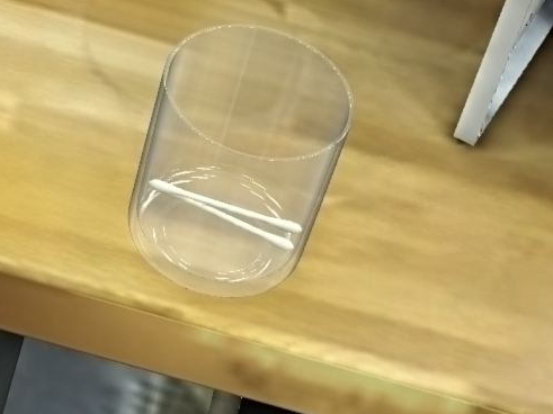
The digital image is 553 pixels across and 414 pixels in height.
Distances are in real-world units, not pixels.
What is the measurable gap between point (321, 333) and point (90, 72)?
0.187m

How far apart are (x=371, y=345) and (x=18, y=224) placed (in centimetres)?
17.2

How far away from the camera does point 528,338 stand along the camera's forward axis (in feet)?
7.136

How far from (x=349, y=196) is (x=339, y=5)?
0.442 ft

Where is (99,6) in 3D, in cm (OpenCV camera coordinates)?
(-8.6, -9.8, 226.9)

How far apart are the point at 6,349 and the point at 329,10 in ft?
0.760

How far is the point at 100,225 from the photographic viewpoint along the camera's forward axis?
7.093 feet

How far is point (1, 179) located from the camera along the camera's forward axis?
2.168m

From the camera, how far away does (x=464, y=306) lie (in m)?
2.180

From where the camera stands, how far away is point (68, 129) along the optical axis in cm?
220.2

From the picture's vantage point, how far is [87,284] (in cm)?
213.3

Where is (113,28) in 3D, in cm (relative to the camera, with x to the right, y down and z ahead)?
(-7.9, -8.6, 226.0)

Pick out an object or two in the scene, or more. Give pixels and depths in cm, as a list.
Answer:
- clear jar (234, 93): 216.3 cm

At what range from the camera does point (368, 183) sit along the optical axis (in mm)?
2224

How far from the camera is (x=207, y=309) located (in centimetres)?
213.9
